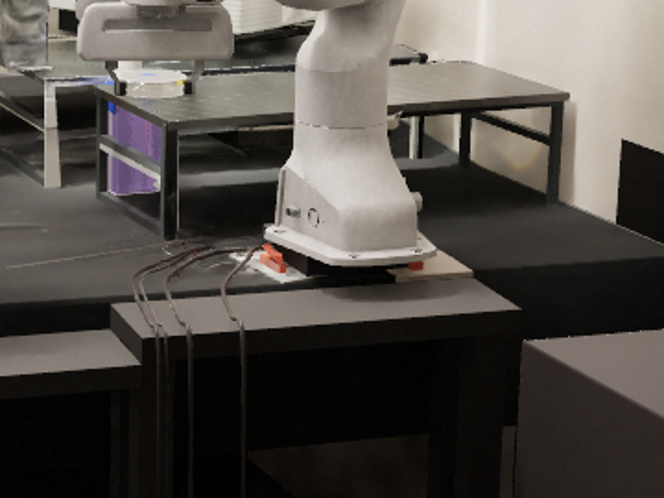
Operator: Work out how far the petri dish lid at (131,80) is from the camera's viewpoint. Roughly is fine.
Robot: 280 cm
Operator: Work out how far point (262,334) is from the camera's viewpoint. Roughly is fine.
Robot: 238 cm
Operator: Work out how far point (353,6) is from the camera's viewpoint. Roughly is fine.
Robot: 256 cm
Operator: Work out how far point (246,37) is from the camera's viewpoint. Roughly is fine.
Robot: 311 cm
Operator: Work out how far point (159,237) is from the camera's viewpoint. Roughly is fine.
Robot: 272 cm
Operator: Work out how far point (585,375) is from the camera's viewpoint. Roughly is fine.
Robot: 236 cm
